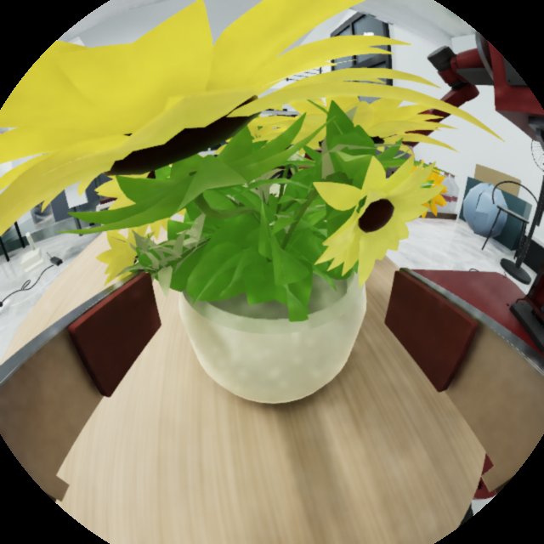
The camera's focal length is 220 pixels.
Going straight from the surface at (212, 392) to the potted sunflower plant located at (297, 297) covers 90 millimeters.
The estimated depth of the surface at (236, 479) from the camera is 77 millimeters.
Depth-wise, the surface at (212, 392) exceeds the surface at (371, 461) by 44 millimeters.
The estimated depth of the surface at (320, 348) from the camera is 86 millimeters.
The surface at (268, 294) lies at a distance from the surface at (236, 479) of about 103 millimeters.
